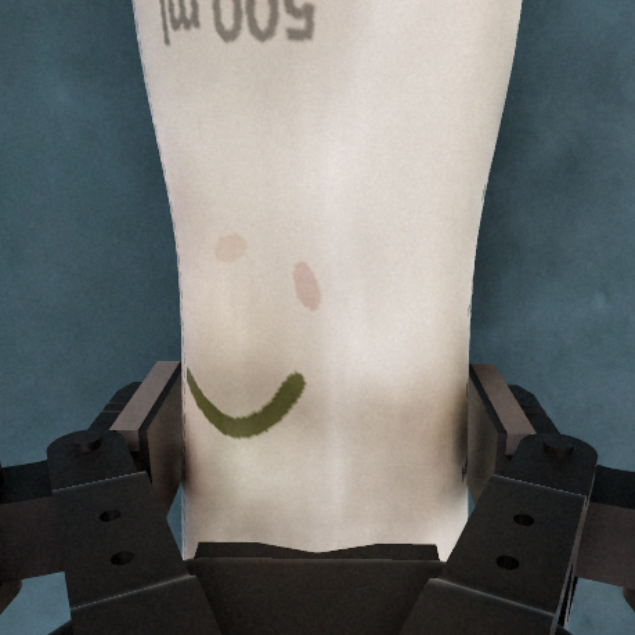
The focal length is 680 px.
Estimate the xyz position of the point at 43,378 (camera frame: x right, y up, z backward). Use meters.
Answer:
(-0.074, -0.016, -0.183)

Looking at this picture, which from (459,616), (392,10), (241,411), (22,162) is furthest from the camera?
(22,162)

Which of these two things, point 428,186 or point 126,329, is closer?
point 428,186

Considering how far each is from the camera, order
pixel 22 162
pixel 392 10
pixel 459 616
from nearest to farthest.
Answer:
pixel 459 616
pixel 392 10
pixel 22 162

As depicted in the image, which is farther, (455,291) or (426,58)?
(455,291)

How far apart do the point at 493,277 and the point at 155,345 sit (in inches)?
3.50

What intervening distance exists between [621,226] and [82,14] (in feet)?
0.443

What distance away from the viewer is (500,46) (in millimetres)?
104

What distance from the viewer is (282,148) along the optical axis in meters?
0.097

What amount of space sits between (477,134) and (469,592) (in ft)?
0.230

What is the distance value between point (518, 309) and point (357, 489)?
3.16 inches

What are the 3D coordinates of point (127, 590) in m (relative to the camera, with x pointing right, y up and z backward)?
(-0.019, -0.028, -0.068)

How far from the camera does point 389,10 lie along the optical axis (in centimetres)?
9.1

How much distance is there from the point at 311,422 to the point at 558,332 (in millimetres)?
91

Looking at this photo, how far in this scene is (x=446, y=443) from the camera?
0.402 feet

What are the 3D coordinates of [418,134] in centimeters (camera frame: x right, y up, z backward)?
(1.5, 2.6, -9.9)

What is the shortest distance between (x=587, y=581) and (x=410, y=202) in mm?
151

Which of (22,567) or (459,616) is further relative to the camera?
(22,567)

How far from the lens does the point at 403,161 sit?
9.9cm

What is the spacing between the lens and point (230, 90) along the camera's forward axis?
0.317 feet

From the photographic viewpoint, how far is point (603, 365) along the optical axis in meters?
0.177

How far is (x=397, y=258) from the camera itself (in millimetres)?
105

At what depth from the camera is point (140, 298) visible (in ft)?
0.575
